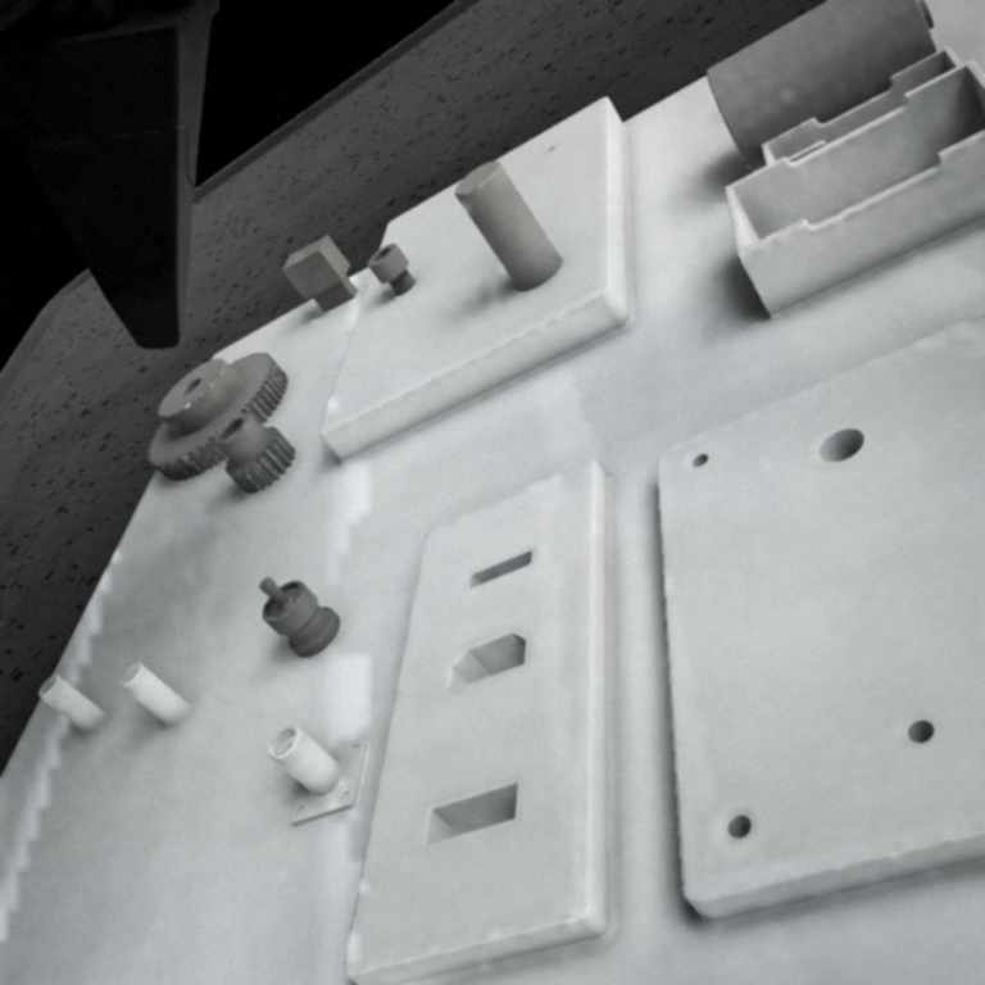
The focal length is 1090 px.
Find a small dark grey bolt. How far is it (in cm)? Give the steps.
Location: (393, 269)
Edges: (378, 250), (409, 289)
Span in pixels = sqrt((409 - 378)^2 + (289 - 250)^2) = 50 px
Physical span ≈ 1.8 cm
Distance from the camera = focal length * physical span / span in pixels = 1090 * 1.8 / 50 = 39.2 cm
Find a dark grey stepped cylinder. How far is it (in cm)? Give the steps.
Location: (295, 608)
Edges: (263, 580), (328, 645)
Span in pixels = sqrt((328 - 263)^2 + (645 - 580)^2) = 92 px
Physical span ≈ 2.4 cm
Distance from the camera = focal length * physical span / span in pixels = 1090 * 2.4 / 92 = 28.4 cm
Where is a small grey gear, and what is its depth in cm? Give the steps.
Location: (253, 458)
Edges: (225, 422), (278, 479)
Span in pixels = sqrt((278 - 225)^2 + (479 - 422)^2) = 78 px
Physical span ≈ 2.8 cm
Distance from the camera = focal length * physical span / span in pixels = 1090 * 2.8 / 78 = 39.1 cm
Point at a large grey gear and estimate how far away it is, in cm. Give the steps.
Location: (186, 446)
Edges: (154, 464), (272, 357)
Span in pixels = sqrt((272 - 154)^2 + (464 - 357)^2) = 159 px
Physical span ≈ 6.1 cm
Distance from the camera = focal length * physical span / span in pixels = 1090 * 6.1 / 159 = 41.8 cm
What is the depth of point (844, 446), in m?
0.22
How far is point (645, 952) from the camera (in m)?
0.17
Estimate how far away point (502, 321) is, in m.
0.33
